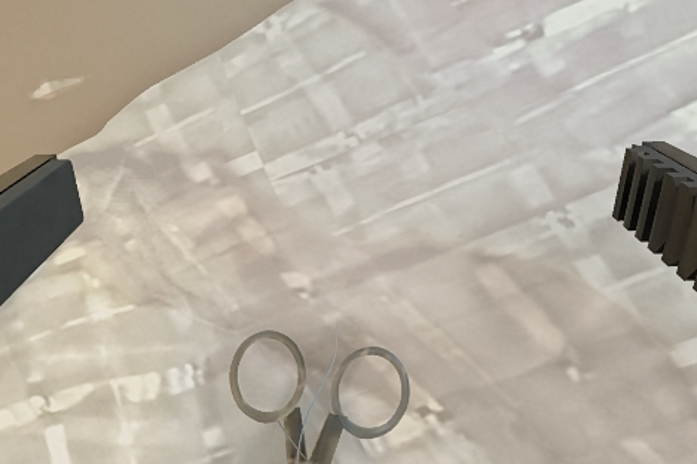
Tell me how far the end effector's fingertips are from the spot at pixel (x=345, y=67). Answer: around 9.1 centimeters
